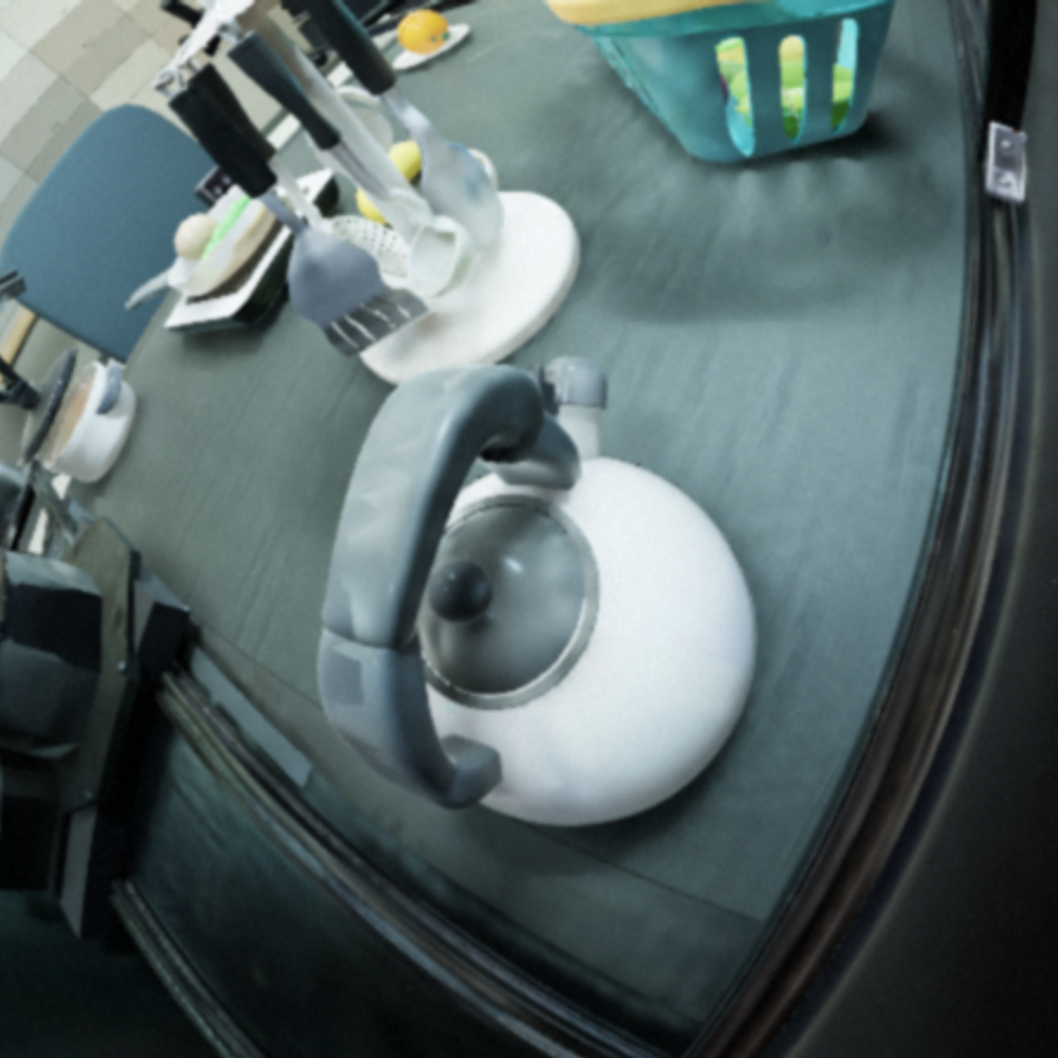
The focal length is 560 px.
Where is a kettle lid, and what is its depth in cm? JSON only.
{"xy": [479, 585], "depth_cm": 12.4}
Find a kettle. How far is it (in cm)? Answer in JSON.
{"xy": [656, 637], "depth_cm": 13.5}
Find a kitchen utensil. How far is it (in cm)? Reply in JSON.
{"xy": [441, 254], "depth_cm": 24.1}
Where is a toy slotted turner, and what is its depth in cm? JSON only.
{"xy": [327, 289], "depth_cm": 20.9}
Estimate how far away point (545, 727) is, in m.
0.13
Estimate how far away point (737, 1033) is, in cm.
13.0
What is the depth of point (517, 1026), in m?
0.16
